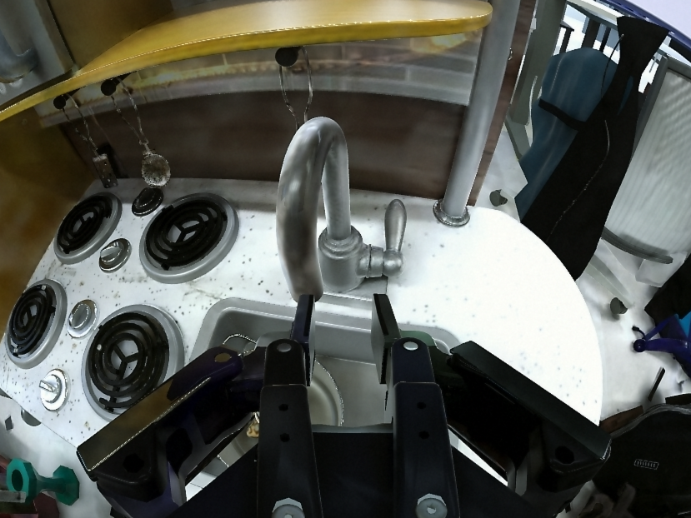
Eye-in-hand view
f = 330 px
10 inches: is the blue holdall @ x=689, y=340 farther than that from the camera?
yep
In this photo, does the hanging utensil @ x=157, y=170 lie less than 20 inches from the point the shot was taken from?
yep
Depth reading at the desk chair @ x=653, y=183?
approximately 17.4 inches
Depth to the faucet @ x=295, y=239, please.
approximately 5.7 inches
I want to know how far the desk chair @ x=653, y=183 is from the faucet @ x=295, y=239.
approximately 28.1 inches
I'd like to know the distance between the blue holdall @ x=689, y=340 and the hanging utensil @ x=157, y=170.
approximately 63.5 inches
